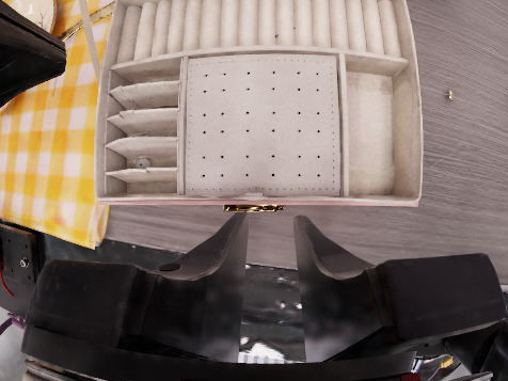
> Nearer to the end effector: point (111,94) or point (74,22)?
point (111,94)
